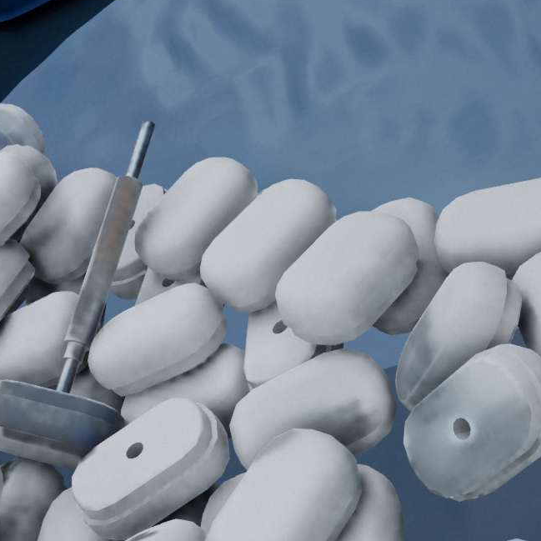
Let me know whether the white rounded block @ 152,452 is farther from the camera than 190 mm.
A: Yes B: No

A

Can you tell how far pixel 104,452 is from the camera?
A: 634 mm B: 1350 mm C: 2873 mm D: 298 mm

D

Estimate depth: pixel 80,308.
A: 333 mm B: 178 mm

A

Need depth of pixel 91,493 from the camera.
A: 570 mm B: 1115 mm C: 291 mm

C

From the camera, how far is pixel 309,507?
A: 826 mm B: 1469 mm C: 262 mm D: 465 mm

C

